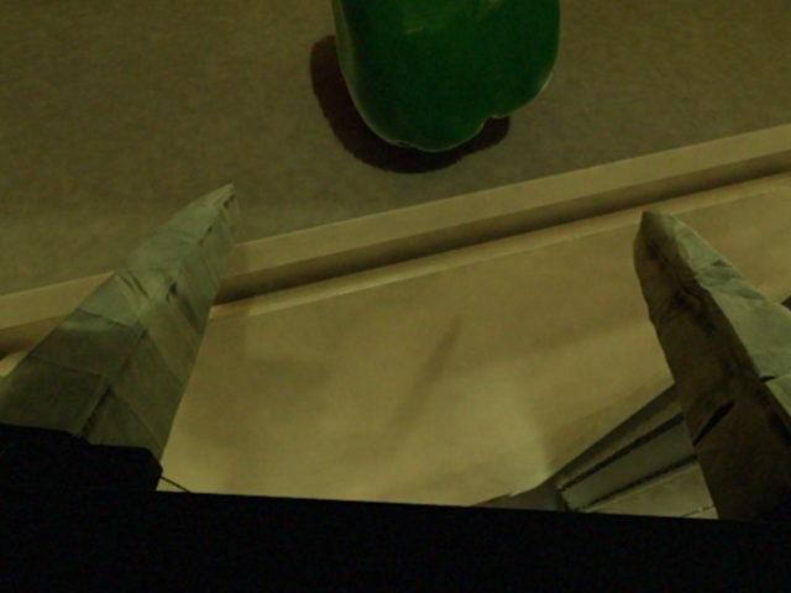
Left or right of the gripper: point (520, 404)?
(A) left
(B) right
(B) right
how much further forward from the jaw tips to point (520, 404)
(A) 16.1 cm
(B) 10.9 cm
(A) 16.1 cm
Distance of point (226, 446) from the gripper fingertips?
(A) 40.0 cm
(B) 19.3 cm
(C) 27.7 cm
(C) 27.7 cm
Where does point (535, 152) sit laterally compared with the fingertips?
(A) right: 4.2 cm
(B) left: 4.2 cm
(A) right: 4.2 cm
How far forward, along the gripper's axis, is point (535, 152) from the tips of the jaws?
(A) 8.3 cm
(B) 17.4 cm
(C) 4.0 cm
(A) 8.3 cm
